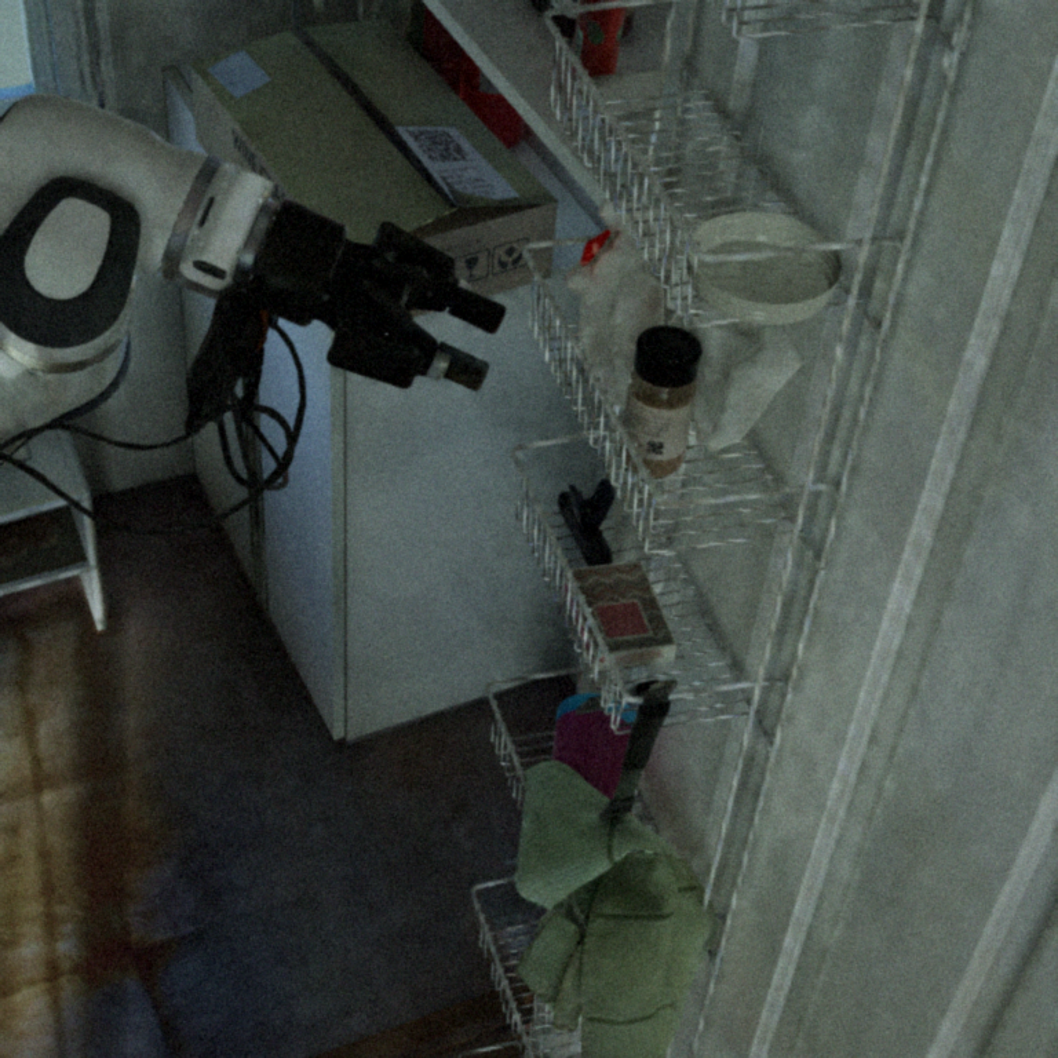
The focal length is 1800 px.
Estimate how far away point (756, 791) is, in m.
1.397
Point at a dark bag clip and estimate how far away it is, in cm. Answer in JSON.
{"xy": [582, 526], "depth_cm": 144.3}
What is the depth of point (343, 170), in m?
2.123
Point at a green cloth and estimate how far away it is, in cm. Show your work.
Position in the image: (631, 962)
Endpoints: (550, 909), (714, 909)
Span in the image = 714 - 550 = 164 px
Actual span ≈ 14.0 cm
Distance from the camera = focal length · actual span / span in the image = 1800 · 14.0 / 164 = 153.7 cm
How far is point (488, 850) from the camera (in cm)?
254.8
